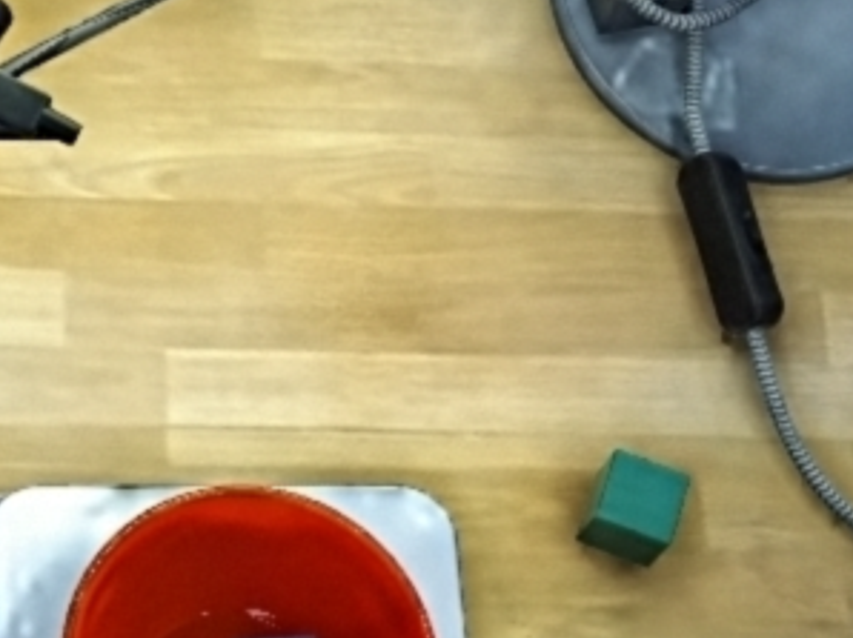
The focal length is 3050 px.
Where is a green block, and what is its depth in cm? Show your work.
Position in the image: (631, 493)
Edges: (618, 554), (649, 461)
Span in the image = sqrt((649 - 618)^2 + (554 - 461)^2) = 98 px
True span: about 3.3 cm
Distance from the camera = focal length * true span / span in the image = 3050 * 3.3 / 98 = 102.7 cm
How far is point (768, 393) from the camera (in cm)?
101.3
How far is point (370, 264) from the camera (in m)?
1.028
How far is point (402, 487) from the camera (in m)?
0.969
